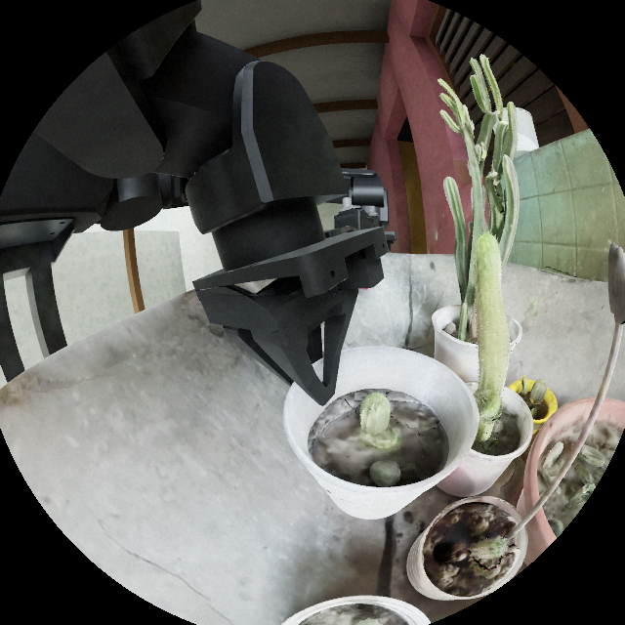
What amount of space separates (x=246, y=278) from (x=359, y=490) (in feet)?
0.31

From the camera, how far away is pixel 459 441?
0.311ft

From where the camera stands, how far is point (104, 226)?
0.25m

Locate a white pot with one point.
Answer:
(441, 385)

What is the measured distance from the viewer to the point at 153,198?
275 mm

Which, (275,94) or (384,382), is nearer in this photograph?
(275,94)

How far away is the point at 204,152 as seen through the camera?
8.1 cm

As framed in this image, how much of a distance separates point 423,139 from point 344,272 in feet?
4.28

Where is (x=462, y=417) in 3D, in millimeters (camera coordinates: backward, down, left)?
(-105, 62, -88)

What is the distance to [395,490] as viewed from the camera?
0.07 metres

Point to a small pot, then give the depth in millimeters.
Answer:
[489, 499], 94 millimeters

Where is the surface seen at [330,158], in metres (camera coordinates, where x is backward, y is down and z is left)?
(-0.093, -0.074, -0.009)

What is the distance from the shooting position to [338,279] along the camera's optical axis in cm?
7.5

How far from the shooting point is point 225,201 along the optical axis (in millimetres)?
77

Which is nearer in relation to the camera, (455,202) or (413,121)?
(455,202)

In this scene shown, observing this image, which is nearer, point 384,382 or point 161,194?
point 384,382

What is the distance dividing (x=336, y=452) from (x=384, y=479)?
40 mm

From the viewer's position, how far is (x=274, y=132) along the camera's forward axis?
0.07 m

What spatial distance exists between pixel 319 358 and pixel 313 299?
65 millimetres
